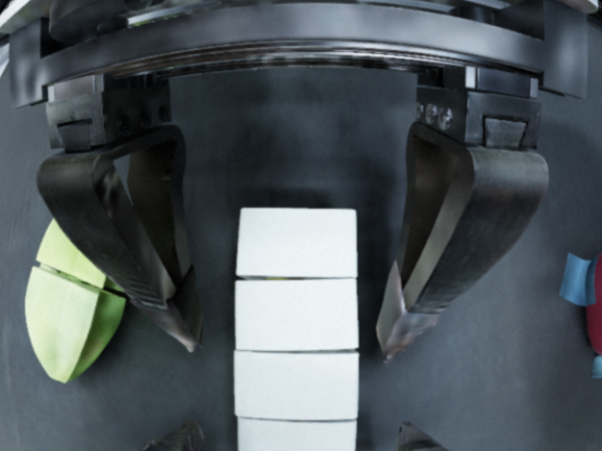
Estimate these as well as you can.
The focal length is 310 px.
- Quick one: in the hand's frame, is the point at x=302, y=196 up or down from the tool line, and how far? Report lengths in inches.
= up by 2.4
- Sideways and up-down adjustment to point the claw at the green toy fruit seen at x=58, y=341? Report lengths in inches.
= left by 3.9; up by 0.7
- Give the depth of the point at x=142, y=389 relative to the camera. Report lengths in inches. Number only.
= 4.5
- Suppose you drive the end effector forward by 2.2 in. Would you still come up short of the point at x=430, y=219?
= no
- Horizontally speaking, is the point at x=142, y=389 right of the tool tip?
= no
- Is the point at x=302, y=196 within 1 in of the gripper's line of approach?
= no
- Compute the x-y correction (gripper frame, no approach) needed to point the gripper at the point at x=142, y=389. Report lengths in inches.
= left by 2.9; down by 0.6
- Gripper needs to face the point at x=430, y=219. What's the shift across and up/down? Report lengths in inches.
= right by 1.7; up by 2.6
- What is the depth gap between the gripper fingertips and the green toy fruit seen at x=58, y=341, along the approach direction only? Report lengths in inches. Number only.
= 0.4
